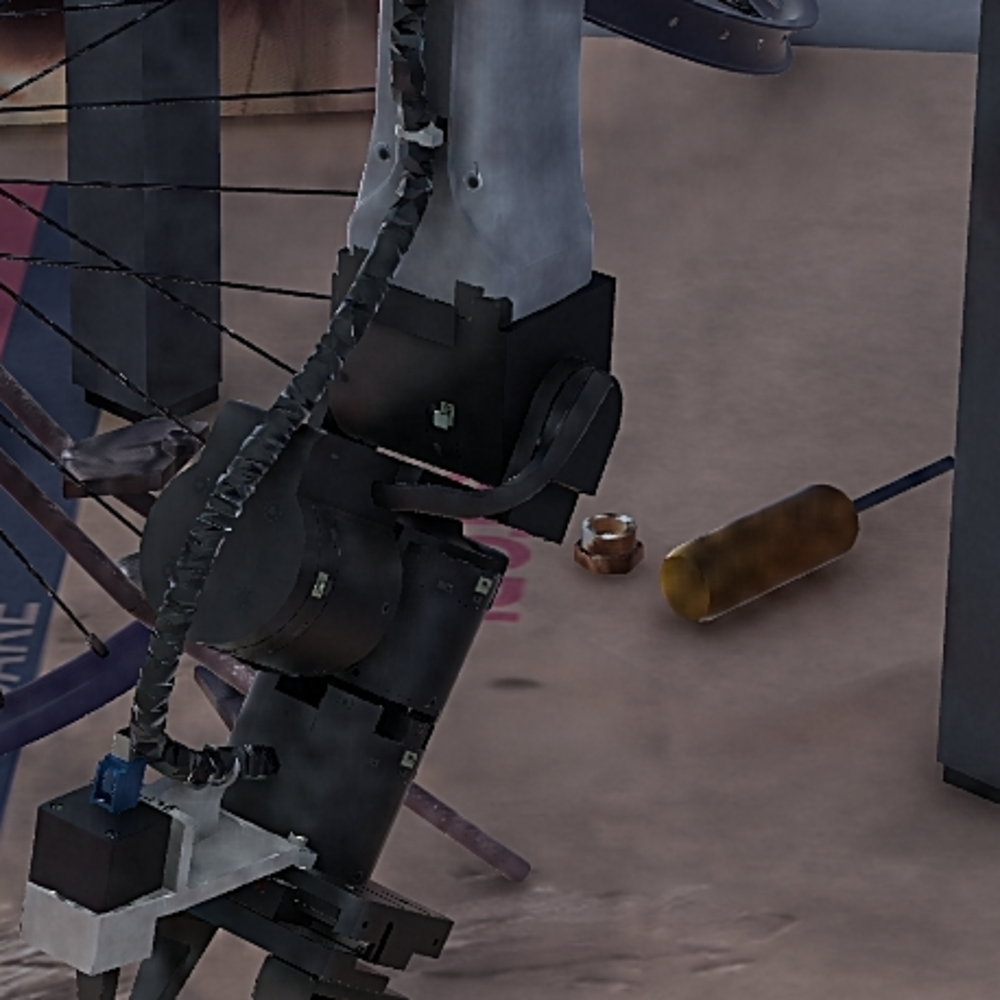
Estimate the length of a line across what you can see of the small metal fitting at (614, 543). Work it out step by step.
Physical size ~ 2.6 cm
Edge pixels: (576, 543), (641, 543)
Apparent size = 641 - 576 = 65 px
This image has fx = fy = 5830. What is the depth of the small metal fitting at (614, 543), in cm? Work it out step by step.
Depth = focal length * physical size / apparent size = 5830 * 2.6 / 65 = 233.2 cm
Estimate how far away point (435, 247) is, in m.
1.745
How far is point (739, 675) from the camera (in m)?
2.269
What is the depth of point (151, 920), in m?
1.713
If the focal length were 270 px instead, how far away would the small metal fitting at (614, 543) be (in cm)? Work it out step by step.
Depth = focal length * physical size / apparent size = 270 * 2.6 / 65 = 10.8 cm
